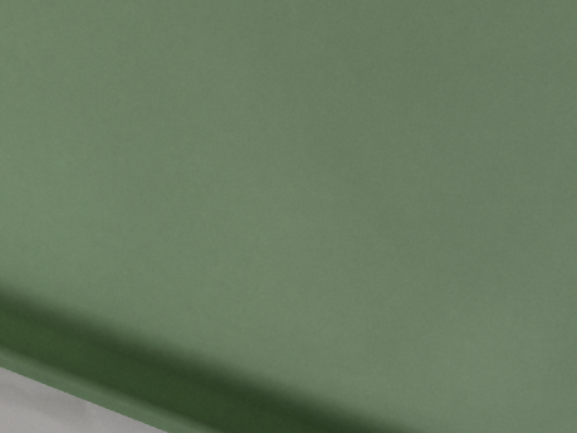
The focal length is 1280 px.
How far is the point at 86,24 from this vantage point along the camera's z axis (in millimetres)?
292

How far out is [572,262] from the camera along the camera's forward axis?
0.854 ft

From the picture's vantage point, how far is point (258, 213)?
290 millimetres

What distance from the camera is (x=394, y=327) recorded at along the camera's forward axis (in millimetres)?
286

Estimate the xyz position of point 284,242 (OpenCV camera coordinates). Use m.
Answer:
(-0.001, 0.006, 0.290)

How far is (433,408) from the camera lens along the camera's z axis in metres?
0.29

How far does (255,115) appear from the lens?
281mm

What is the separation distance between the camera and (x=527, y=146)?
0.26 metres

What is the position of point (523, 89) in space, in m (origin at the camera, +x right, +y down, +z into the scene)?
(0.046, -0.025, 0.251)

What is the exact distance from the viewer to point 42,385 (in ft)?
1.14

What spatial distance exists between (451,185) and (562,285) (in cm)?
3.0

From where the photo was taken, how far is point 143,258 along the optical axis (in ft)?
1.02

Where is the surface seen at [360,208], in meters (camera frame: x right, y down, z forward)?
(0.015, -0.002, 0.278)
